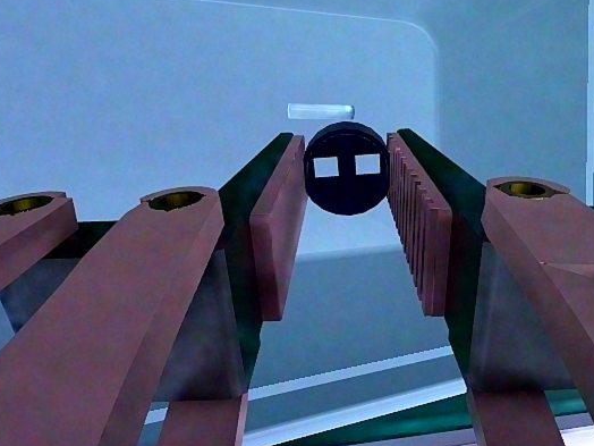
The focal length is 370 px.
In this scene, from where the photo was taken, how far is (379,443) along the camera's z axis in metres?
0.155

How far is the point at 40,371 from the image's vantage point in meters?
0.023

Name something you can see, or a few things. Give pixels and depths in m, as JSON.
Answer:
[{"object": "black end cap", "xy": [336, 196], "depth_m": 0.111}]

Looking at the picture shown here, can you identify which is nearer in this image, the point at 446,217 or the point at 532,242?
the point at 532,242

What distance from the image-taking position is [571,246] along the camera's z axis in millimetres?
29

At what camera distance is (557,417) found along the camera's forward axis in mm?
176

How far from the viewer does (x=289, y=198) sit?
0.246ft

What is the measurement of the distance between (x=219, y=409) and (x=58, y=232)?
0.030 meters

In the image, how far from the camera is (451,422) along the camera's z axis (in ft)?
0.534

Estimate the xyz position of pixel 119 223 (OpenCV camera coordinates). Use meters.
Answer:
(-0.018, 0.000, 0.042)

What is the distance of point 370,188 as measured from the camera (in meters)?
0.108

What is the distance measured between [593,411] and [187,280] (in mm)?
30

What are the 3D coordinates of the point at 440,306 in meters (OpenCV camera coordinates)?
(0.023, 0.013, 0.058)

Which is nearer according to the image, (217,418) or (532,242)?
(532,242)

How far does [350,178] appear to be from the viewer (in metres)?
0.103
